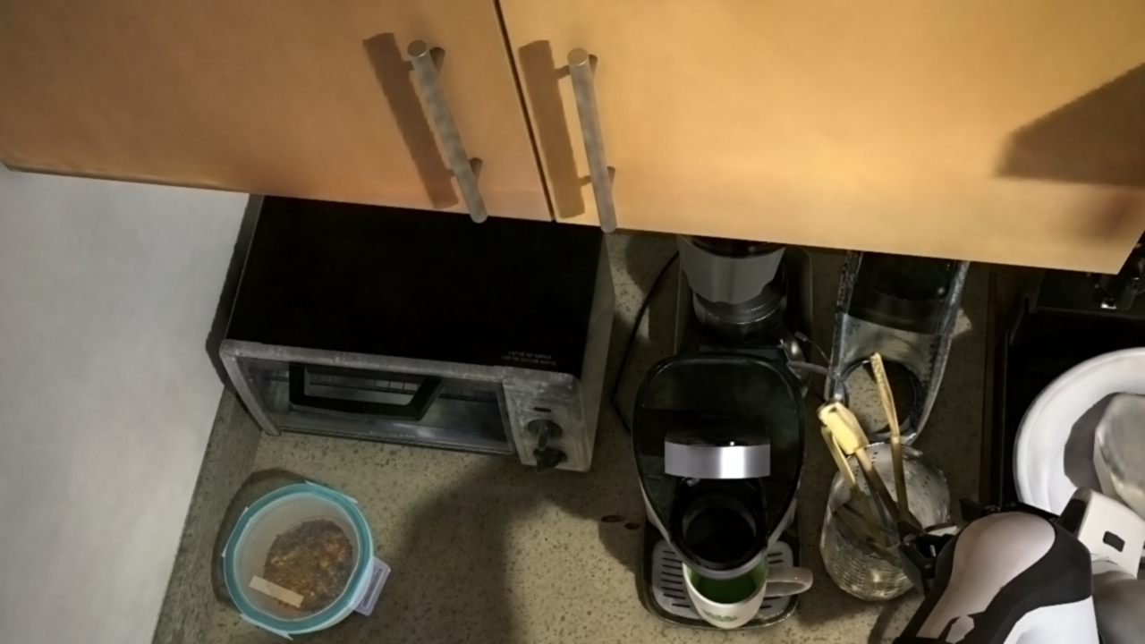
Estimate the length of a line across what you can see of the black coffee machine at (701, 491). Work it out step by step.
Real span ≈ 13.9 cm
Endpoints: (642, 491), (798, 491)
Span in pixels = 798 − 642 = 156 px
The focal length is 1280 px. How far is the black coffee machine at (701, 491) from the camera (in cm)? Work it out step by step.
Distance = focal length × real span ÷ span in pixels = 1280 × 13.9 ÷ 156 = 114.1 cm
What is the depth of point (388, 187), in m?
0.96
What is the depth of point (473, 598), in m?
1.45
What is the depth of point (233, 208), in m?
1.45
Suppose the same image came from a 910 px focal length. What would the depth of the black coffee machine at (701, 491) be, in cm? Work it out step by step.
Distance = focal length × real span ÷ span in pixels = 910 × 13.9 ÷ 156 = 81.1 cm
